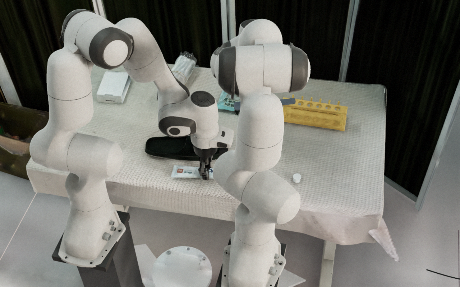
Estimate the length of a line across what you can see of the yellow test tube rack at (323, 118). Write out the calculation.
Real size: about 9.1 cm
Opposite edges: (312, 125), (316, 101)
Apparent size = sqrt((316 - 312)^2 + (125 - 101)^2) = 24 px
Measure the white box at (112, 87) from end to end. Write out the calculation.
Real size: about 10.2 cm
Opposite edges: (100, 83), (126, 92)
Apparent size = sqrt((126 - 100)^2 + (92 - 83)^2) = 28 px
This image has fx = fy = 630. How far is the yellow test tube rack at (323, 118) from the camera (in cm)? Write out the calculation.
Depth = focal length * real size / apparent size = 630 * 9.1 / 24 = 238.9 cm
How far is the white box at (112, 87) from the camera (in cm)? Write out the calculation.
Depth = focal length * real size / apparent size = 630 * 10.2 / 28 = 229.5 cm
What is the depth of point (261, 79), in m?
1.421
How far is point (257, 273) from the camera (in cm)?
175.2
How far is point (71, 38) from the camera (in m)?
1.570
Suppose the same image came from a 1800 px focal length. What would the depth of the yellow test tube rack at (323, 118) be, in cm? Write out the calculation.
Depth = focal length * real size / apparent size = 1800 * 9.1 / 24 = 682.5 cm
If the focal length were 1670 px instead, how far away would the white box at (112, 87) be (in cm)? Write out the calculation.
Depth = focal length * real size / apparent size = 1670 * 10.2 / 28 = 608.4 cm
